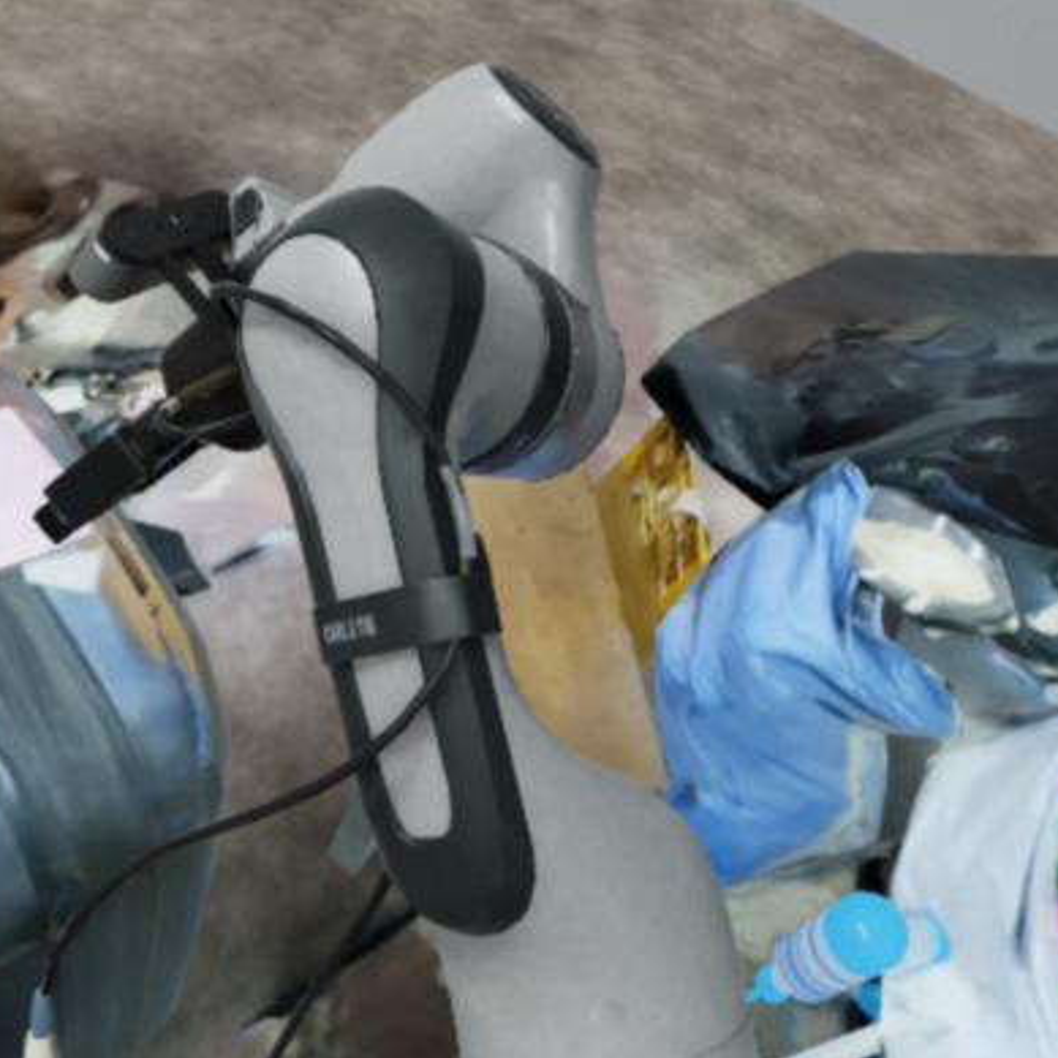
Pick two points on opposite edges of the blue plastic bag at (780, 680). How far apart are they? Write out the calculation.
True size ~ 35.5 cm
Opposite edges: (724, 544), (852, 851)
Size in the image = sqrt((852 - 724)**2 + (851 - 544)**2) = 333 px
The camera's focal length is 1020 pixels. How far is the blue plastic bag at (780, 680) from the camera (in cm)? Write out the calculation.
Depth = focal length * true size / size in the image = 1020 * 35.5 / 333 = 108.7 cm
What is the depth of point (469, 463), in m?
0.401
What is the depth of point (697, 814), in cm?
119.8
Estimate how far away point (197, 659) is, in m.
0.655
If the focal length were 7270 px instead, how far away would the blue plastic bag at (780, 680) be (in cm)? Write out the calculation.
Depth = focal length * true size / size in the image = 7270 * 35.5 / 333 = 775.0 cm
